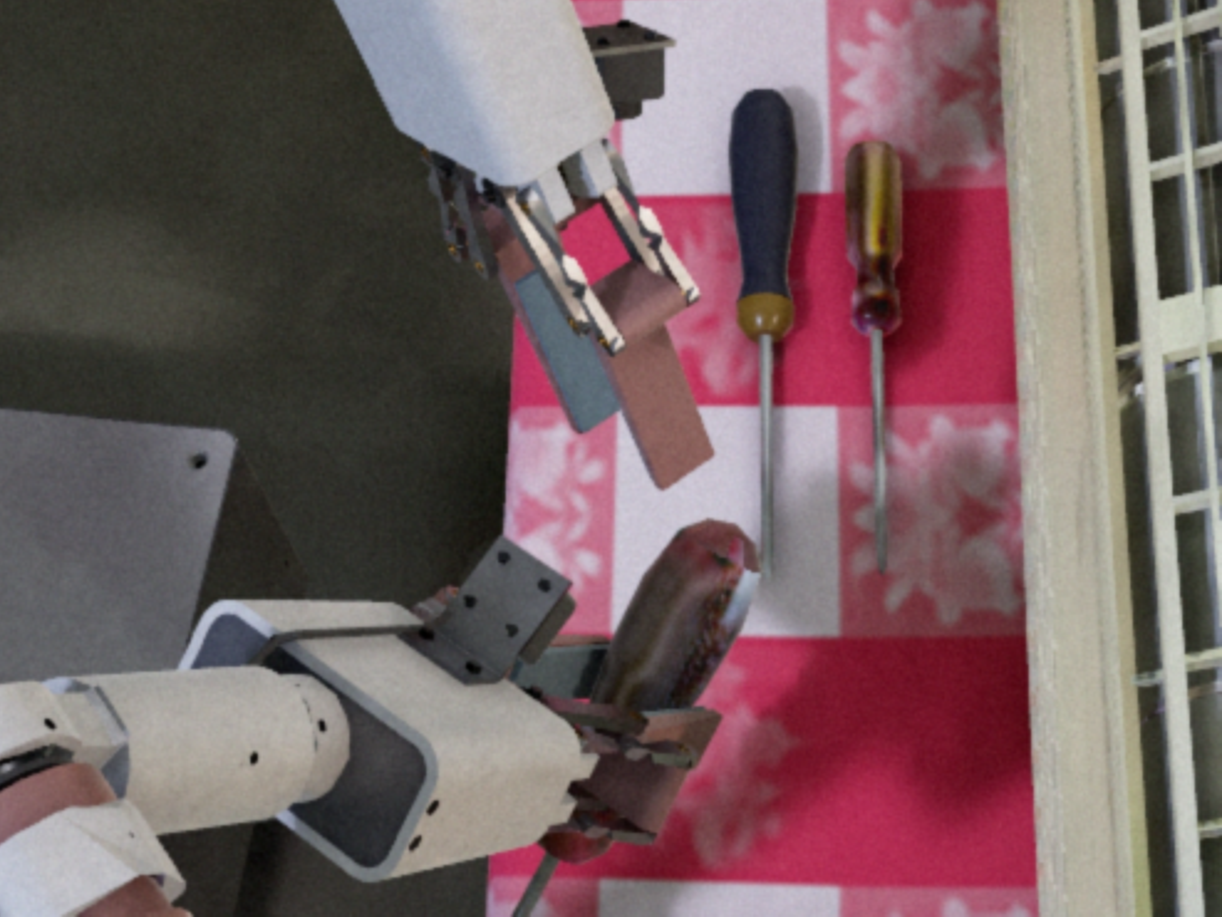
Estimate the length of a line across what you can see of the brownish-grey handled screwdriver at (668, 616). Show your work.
Actual span ≈ 3.5 cm
Edge pixels: (632, 598), (730, 647)
Span in pixels = √((730 − 632)² + (647 − 598)²) = 110 px
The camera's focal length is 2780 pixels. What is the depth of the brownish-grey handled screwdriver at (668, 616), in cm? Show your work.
Depth = focal length × actual span ÷ span in pixels = 2780 × 3.5 ÷ 110 = 88.5 cm
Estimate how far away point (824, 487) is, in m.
1.094
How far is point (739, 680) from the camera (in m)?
1.062
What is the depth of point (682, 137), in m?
1.182
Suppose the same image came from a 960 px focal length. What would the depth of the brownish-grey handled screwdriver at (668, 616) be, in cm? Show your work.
Depth = focal length × actual span ÷ span in pixels = 960 × 3.5 ÷ 110 = 30.5 cm
